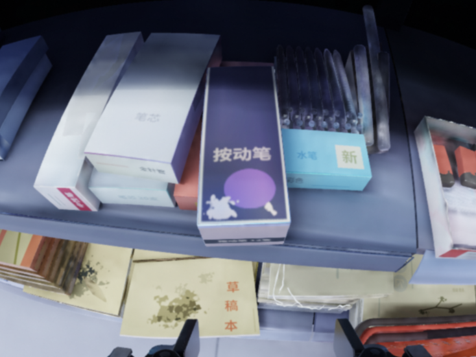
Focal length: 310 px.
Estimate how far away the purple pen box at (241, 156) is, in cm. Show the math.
True size ≈ 5.2 cm
Edges: (199, 156), (284, 156)
Size in the image = 284 − 199 = 85 px
Distance = focal length × true size ÷ size in the image = 310 × 5.2 ÷ 85 = 19.0 cm
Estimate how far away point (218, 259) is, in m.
0.613
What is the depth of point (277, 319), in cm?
61.3
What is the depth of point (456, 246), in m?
0.235
